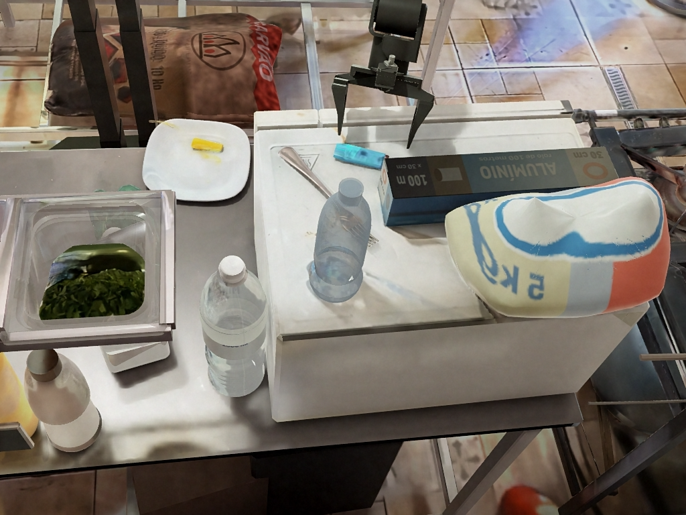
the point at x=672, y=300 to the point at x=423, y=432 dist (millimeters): 655
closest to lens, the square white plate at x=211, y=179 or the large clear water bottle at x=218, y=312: large clear water bottle
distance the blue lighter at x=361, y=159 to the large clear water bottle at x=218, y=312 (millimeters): 307
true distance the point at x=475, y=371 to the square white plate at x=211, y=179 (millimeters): 636
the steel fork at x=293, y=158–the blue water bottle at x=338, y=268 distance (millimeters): 259
